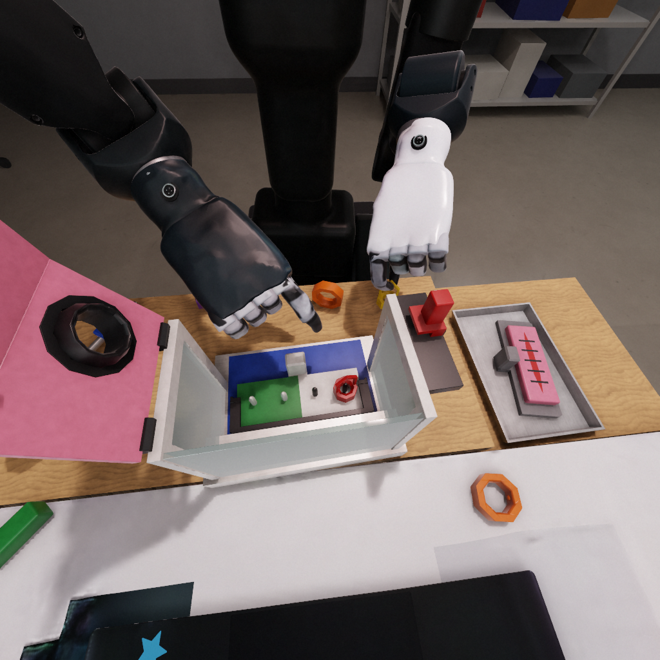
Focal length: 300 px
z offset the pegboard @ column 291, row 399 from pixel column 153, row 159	10.7cm.
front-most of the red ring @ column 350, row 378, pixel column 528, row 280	The red ring @ column 350, row 378.
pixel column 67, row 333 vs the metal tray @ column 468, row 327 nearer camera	Pixel column 67, row 333.
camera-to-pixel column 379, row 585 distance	26.4cm.
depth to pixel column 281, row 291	24.2cm.
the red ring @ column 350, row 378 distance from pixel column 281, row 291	11.8cm.
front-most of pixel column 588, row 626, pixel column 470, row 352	Pixel column 588, row 626.
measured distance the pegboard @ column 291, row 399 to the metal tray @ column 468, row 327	28.6cm.
